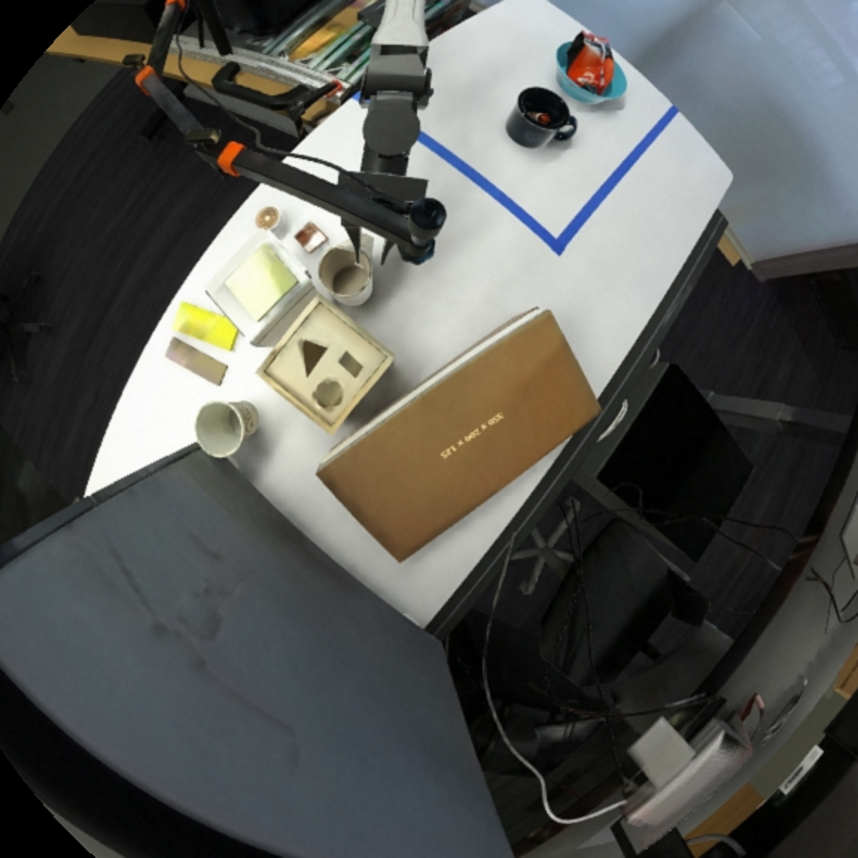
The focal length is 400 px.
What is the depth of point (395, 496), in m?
0.544
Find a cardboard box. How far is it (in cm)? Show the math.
Position in the image: (507, 374)
Opposite edges: (352, 515), (573, 354)
Size in the image = sqrt((573 - 352)**2 + (515 - 354)**2) = 273 px
Physical size ~ 39.9 cm
Distance from the camera = focal length * physical size / size in the image = 400 * 39.9 / 273 = 58.5 cm
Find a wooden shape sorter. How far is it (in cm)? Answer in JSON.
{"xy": [292, 355], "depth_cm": 48.9}
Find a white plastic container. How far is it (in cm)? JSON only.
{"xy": [279, 316], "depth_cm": 48.8}
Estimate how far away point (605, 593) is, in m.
1.056
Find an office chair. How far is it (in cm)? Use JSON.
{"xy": [45, 326], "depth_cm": 90.4}
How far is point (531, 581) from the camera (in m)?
1.563
